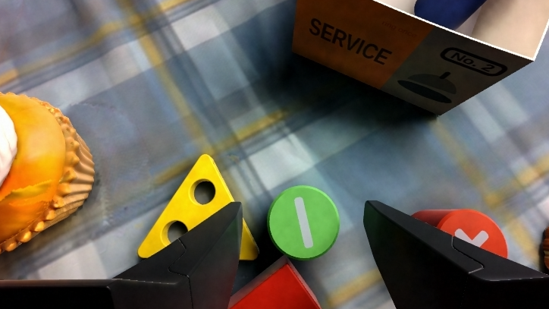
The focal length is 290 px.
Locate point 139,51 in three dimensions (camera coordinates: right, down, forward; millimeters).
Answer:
(-74, -57, 157)

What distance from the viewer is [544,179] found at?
14.3 cm

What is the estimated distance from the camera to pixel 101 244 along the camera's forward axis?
13.7 cm

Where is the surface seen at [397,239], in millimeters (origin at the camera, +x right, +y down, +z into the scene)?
(36, 25, 83)

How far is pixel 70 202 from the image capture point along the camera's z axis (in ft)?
0.396

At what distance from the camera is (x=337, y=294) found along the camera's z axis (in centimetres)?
13.3

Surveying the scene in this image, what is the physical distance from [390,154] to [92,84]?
0.162 m

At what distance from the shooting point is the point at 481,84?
4.54 inches

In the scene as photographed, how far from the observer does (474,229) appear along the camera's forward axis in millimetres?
109

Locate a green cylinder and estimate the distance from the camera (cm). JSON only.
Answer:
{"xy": [293, 230], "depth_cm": 10.9}

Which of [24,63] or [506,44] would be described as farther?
[24,63]

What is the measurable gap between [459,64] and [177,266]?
119 millimetres

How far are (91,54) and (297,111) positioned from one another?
11.8 centimetres

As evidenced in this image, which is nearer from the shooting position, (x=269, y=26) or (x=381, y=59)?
(x=381, y=59)

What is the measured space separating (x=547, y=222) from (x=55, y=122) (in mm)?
225

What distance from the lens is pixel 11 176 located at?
0.329 ft

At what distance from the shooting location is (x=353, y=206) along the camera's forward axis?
0.460 ft
